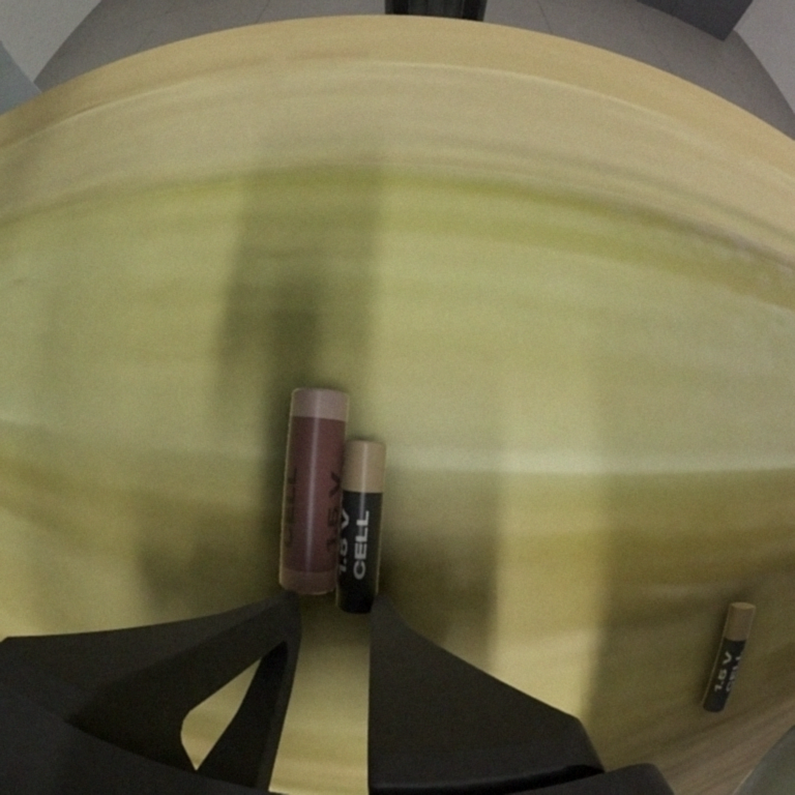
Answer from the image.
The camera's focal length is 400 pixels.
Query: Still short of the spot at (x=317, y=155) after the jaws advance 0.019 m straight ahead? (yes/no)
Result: yes
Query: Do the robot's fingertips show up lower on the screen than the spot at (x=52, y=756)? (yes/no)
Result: no
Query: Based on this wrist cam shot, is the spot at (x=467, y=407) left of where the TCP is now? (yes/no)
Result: no
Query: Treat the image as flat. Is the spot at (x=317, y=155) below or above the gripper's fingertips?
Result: above
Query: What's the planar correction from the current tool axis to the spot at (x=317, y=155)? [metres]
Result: 0.012 m to the left, then 0.137 m up
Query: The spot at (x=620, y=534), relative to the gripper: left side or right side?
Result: right
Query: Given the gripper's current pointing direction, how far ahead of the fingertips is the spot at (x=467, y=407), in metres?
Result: 0.016 m
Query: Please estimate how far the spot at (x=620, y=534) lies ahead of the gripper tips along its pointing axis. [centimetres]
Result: 0.8 cm
